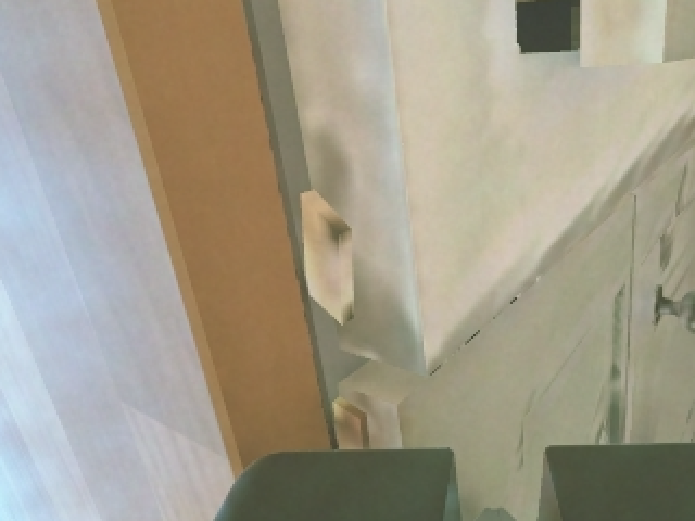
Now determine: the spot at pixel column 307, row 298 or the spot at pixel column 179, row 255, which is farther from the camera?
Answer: The spot at pixel column 307, row 298
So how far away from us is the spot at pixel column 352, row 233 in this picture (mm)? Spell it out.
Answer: One hundred eight millimetres
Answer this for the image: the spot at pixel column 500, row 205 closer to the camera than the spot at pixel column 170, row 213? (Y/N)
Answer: N
